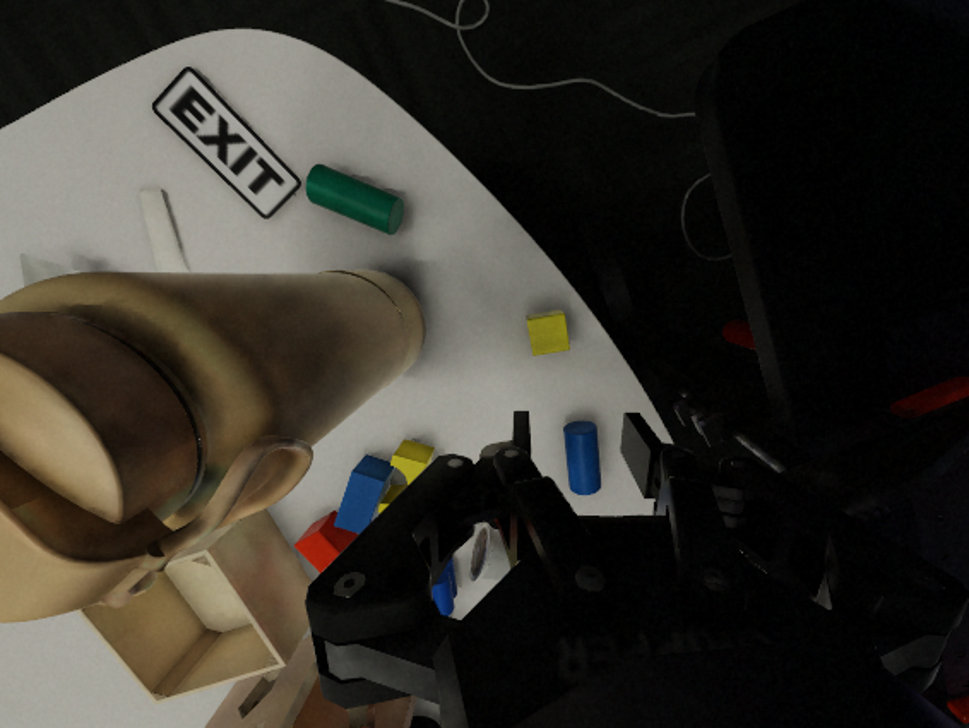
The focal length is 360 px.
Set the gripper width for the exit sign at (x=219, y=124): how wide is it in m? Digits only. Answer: 0.042
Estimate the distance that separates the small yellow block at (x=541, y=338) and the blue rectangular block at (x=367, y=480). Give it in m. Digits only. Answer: 0.195
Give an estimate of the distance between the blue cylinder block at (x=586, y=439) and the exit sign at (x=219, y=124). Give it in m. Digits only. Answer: 0.367
